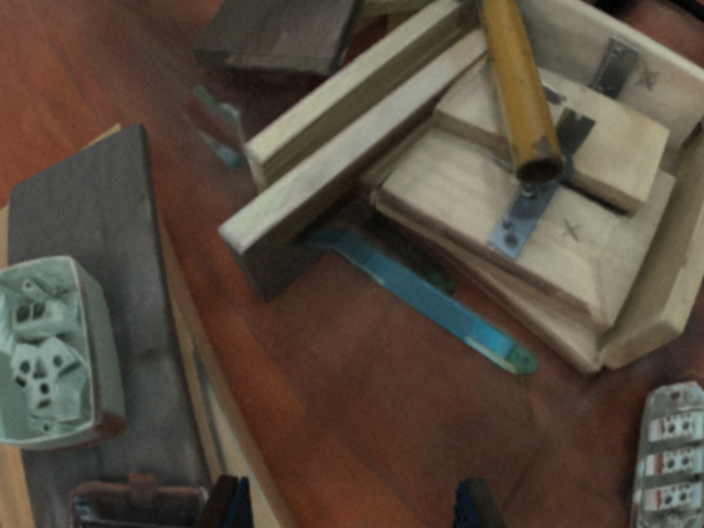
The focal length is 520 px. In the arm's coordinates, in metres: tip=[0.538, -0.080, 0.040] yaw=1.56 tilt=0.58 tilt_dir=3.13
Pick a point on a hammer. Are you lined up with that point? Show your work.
Hammer: pixel (511, 61)
Going straight down, the gripper lands at: (356, 493)
Gap right in the image: about 0.093 m
Gap up in the image: about 0.229 m
Image right, in the arm's axes = (cos(yaw), sin(yaw)) = (cos(1.56), sin(1.56)) = (0.011, 1.000)
Image up, in the arm's axes = (-sin(yaw), cos(yaw)) = (-1.000, 0.011)
Move = gap right * image right + gap up * image up = 0.093 * (0.011, 1.000) + 0.229 * (-1.000, 0.011) = (-0.228, 0.096) m
New position = tip + move = (0.538, -0.080) + (-0.228, 0.096) = (0.310, 0.016) m
Distance to move = sqrt((-0.228)^2 + 0.096^2) = 0.247 m
Lined up (within 0.02 m)? 0.247 >= 0.02, so no
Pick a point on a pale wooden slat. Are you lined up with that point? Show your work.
Pale wooden slat: pixel (319, 208)
Going straight down, the gripper lands at: (356, 493)
Gap right in the image: about -0.020 m
Gap up in the image: about 0.145 m
Image right, in the arm's axes = (cos(yaw), sin(yaw)) = (cos(1.56), sin(1.56)) = (0.011, 1.000)
Image up, in the arm's axes = (-sin(yaw), cos(yaw)) = (-1.000, 0.011)
Move = gap right * image right + gap up * image up = -0.020 * (0.011, 1.000) + 0.145 * (-1.000, 0.011) = (-0.145, -0.018) m
New position = tip + move = (0.538, -0.080) + (-0.145, -0.018) = (0.393, -0.098) m
Distance to move = sqrt((-0.145)^2 + (-0.018)^2) = 0.146 m
Lined up (within 0.02 m)? 0.146 >= 0.02, so no
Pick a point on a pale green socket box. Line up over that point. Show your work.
Pale green socket box: pixel (25, 369)
Going straight down, the gripper lands at: (356, 493)
Gap right in the image: about -0.144 m
Gap up in the image: about 0.040 m
Image right, in the arm's axes = (cos(yaw), sin(yaw)) = (cos(1.56), sin(1.56)) = (0.011, 1.000)
Image up, in the arm's axes = (-sin(yaw), cos(yaw)) = (-1.000, 0.011)
Move = gap right * image right + gap up * image up = -0.144 * (0.011, 1.000) + 0.040 * (-1.000, 0.011) = (-0.042, -0.144) m
New position = tip + move = (0.538, -0.080) + (-0.042, -0.144) = (0.496, -0.224) m
Distance to move = sqrt((-0.042)^2 + (-0.144)^2) = 0.150 m
Already lined up (within 0.02 m)? 0.150 >= 0.02, so no
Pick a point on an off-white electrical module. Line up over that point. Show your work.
Off-white electrical module: pixel (682, 444)
Going straight down, the gripper lands at: (356, 493)
Gap right in the image: about 0.188 m
Gap up in the image: about 0.007 m
Image right, in the arm's axes = (cos(yaw), sin(yaw)) = (cos(1.56), sin(1.56)) = (0.011, 1.000)
Image up, in the arm's axes = (-sin(yaw), cos(yaw)) = (-1.000, 0.011)
Move = gap right * image right + gap up * image up = 0.188 * (0.011, 1.000) + 0.007 * (-1.000, 0.011) = (-0.005, 0.188) m
New position = tip + move = (0.538, -0.080) + (-0.005, 0.188) = (0.533, 0.108) m
Distance to move = sqrt((-0.005)^2 + 0.188^2) = 0.188 m
Already lined up (within 0.02 m)? 0.188 >= 0.02, so no
